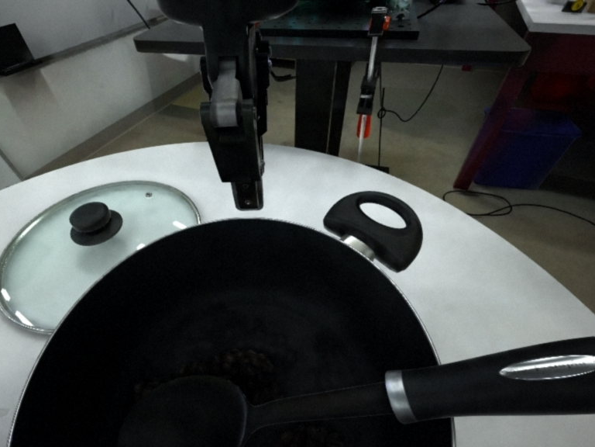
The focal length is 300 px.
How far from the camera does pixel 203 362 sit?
266 millimetres

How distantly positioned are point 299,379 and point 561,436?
204 mm

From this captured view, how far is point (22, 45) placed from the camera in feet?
4.31

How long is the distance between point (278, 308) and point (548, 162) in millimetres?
1743

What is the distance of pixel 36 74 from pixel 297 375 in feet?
6.45

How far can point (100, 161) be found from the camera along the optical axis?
0.51 meters

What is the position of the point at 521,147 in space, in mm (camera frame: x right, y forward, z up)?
(1011, 1507, 349)

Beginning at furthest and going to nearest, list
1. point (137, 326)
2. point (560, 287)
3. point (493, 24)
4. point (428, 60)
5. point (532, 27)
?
point (532, 27) → point (493, 24) → point (428, 60) → point (560, 287) → point (137, 326)

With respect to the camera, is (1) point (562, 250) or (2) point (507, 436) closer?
(2) point (507, 436)

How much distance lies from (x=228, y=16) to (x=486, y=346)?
0.34m

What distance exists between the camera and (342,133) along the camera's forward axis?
6.726 ft

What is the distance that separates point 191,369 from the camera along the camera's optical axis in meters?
0.26

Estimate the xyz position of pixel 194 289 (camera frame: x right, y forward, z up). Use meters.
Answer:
(-0.107, 0.302, -0.067)

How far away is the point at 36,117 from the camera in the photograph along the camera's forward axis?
4.787ft

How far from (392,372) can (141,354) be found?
0.22m

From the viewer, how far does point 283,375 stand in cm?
27.2

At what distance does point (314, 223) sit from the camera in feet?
1.35

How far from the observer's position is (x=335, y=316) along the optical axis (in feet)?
0.99

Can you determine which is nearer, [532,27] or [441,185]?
[532,27]

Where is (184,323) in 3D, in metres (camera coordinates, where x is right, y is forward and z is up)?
(-0.116, 0.298, -0.101)

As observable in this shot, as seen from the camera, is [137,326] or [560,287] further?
[560,287]

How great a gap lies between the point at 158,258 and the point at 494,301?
340mm

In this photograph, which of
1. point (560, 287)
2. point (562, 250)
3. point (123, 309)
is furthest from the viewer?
point (562, 250)
